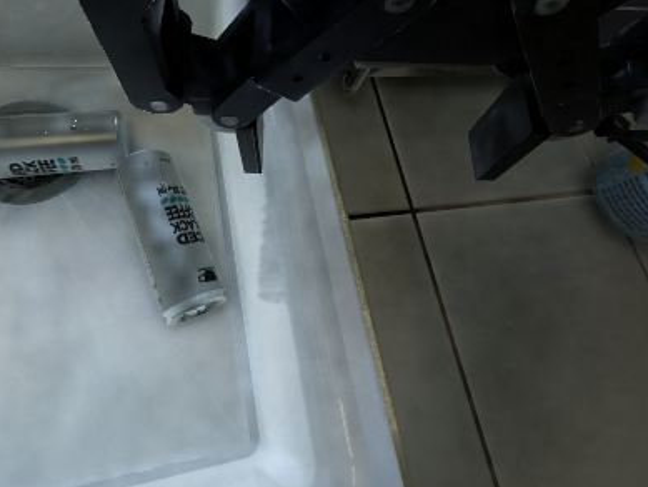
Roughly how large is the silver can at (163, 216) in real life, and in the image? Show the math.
True size ≈ 16.2 cm
Edge pixels: (141, 150), (198, 316)
Apparent size = √((198 - 141)² + (316 - 150)²) = 176 px
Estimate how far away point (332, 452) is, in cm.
19.3
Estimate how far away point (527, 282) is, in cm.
24.5
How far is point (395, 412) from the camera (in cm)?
20.1
